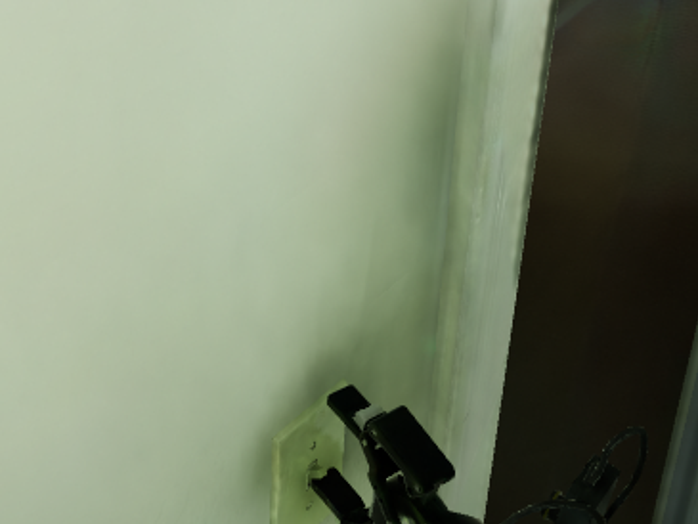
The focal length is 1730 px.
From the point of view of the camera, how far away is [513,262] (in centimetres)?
133.4

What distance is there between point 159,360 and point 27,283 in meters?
0.15

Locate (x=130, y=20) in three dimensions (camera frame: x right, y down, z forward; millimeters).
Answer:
(-108, -120, 854)

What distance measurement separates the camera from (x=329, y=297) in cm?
115.1

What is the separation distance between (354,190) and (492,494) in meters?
1.80

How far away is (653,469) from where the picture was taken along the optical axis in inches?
114.63

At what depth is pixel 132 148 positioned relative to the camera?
90.1 cm

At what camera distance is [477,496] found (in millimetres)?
1490

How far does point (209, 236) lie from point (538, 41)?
12.69 inches

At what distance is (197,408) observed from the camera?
1.07 metres

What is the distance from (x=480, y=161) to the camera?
120.6cm

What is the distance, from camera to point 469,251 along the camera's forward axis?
125.7 centimetres

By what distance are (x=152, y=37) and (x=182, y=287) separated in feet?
0.59

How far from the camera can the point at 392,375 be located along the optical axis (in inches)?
50.61

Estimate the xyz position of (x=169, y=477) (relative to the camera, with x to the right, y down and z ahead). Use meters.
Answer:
(-0.112, 0.133, 1.077)

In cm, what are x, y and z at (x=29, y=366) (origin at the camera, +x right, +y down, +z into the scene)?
(-16.8, 5.5, 90.8)

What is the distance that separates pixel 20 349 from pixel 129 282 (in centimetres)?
8.2
